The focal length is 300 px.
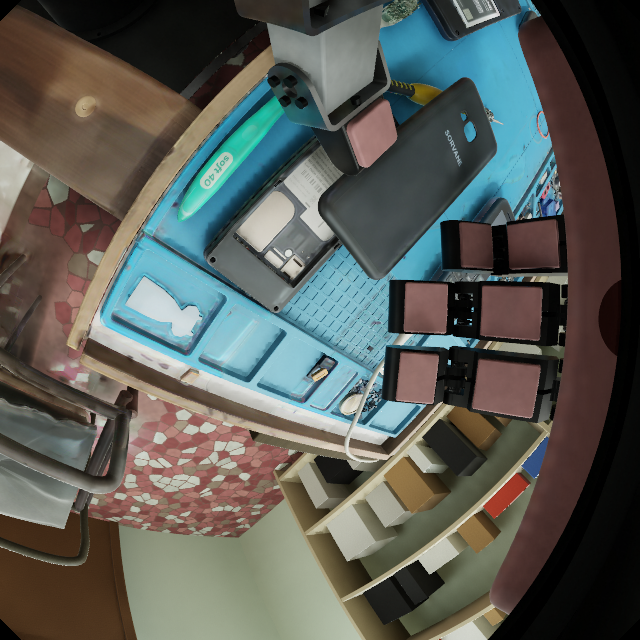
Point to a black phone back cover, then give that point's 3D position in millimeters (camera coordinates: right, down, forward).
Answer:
(407, 204), at (41, -54, 131)

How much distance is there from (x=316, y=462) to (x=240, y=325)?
151.5 cm

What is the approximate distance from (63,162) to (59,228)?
816 mm

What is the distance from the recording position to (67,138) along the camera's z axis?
0.095m

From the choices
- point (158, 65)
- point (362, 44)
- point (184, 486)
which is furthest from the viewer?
point (184, 486)

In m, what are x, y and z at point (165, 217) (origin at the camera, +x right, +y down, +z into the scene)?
(-0.071, -0.047, 0.121)

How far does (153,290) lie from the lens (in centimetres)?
13.3

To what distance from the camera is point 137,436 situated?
104.7 centimetres

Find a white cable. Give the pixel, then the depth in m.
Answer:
(374, 376), 0.222 m

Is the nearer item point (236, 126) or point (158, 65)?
point (236, 126)

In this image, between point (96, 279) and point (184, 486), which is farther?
point (184, 486)

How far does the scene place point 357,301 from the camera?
7.74 inches

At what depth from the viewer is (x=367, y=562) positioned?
120.3 centimetres

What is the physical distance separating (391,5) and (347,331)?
210mm

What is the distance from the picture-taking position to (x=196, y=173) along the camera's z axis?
4.66 inches

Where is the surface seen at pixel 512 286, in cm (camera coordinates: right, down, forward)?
(8.6, -1.5, 11.5)

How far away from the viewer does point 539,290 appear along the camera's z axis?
10.6 centimetres

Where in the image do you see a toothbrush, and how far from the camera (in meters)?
(227,151), 0.111 meters

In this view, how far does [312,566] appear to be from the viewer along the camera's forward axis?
137.1 centimetres

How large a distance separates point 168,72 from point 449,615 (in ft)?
6.397
